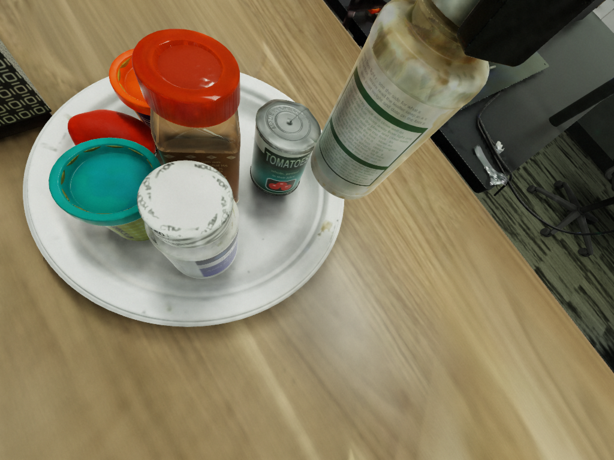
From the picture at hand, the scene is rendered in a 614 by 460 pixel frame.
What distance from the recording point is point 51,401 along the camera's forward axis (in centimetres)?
13.9

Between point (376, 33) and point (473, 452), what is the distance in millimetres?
279

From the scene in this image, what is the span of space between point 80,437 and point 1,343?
7.0 centimetres

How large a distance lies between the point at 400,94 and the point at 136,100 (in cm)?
15.5

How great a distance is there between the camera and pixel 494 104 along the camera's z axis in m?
0.539

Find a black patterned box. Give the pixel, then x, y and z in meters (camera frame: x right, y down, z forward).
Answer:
[39, 119], at (-0.193, -0.080, 0.180)

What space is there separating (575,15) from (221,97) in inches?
4.34

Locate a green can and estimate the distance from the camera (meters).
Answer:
[278, 120], 0.164 meters

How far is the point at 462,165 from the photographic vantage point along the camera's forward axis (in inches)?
18.00

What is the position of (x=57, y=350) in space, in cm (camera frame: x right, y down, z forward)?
(-14.7, 7.1, 14.6)

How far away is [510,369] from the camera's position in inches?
8.80

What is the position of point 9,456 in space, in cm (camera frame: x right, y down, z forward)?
(-15.3, 11.6, 12.8)

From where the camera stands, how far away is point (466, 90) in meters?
0.075

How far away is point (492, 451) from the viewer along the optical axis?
195 millimetres

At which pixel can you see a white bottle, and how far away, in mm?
[408, 61], 72 mm

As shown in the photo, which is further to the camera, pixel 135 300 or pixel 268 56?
pixel 268 56

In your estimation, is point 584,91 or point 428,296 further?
point 584,91

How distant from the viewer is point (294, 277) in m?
0.177

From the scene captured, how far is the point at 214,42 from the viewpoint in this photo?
11.6cm

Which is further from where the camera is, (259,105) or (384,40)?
(259,105)
